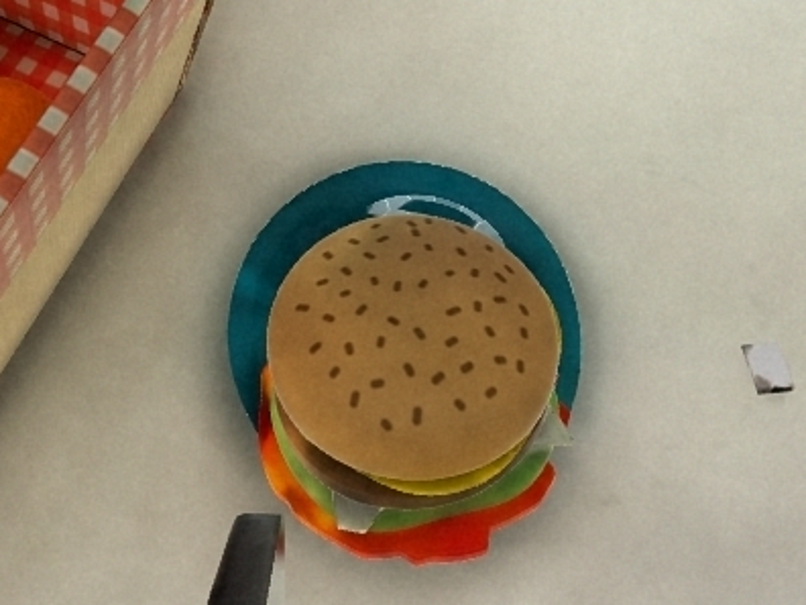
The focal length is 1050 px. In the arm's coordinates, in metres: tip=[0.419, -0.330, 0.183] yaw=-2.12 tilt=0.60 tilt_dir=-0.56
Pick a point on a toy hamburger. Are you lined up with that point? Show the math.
Toy hamburger: pixel (448, 414)
Spot straight below the gripper: (478, 600)
Gap right in the picture ≈ -0.013 m
Gap up in the picture ≈ 0.029 m
Picture right, in the arm's axes = (cos(yaw), sin(yaw)) = (cos(-2.12), sin(-2.12)) = (-0.522, -0.853)
Picture up, in the arm's axes = (-sin(yaw), cos(yaw)) = (0.853, -0.522)
Move = gap right × picture right + gap up × picture up = -0.013 × (-0.522, -0.853) + 0.029 × (0.853, -0.522) = (0.032, -0.004) m
New position = tip + move = (0.419, -0.330) + (0.032, -0.004) = (0.451, -0.334) m
Distance to move = √(0.032² + (-0.004)²) = 0.032 m
Lined up (within 0.02 m)? 0.032 ≥ 0.02, so no
